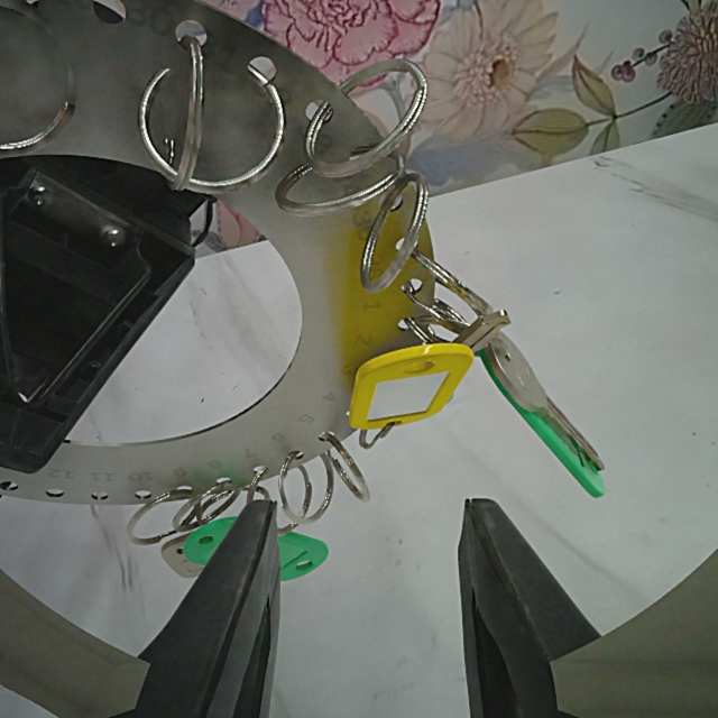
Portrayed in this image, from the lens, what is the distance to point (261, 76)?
0.097 meters

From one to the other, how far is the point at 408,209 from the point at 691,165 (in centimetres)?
44.5

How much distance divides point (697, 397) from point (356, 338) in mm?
231

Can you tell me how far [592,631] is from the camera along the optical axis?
7.3 cm

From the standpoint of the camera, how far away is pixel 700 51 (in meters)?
0.570

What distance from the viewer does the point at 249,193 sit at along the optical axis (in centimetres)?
11.2

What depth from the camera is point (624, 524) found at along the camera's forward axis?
0.270 metres

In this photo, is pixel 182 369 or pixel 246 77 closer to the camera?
pixel 246 77

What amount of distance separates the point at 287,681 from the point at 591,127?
54.3 centimetres

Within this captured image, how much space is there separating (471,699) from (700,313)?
0.312 metres

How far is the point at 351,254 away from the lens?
0.124m

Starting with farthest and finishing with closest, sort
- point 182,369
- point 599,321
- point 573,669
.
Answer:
1. point 182,369
2. point 599,321
3. point 573,669

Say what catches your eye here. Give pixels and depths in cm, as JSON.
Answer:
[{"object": "yellow key tag", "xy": [388, 377], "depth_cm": 12.2}, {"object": "steel keyring hoop", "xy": [356, 277], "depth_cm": 12.9}]

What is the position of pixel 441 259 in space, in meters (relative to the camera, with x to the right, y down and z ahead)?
(0.059, -0.071, 0.484)

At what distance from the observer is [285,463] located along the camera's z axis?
0.554ft

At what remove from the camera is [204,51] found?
0.093m

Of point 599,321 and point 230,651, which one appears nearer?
point 230,651

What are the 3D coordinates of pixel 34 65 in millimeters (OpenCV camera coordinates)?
(-44, -40, 92)
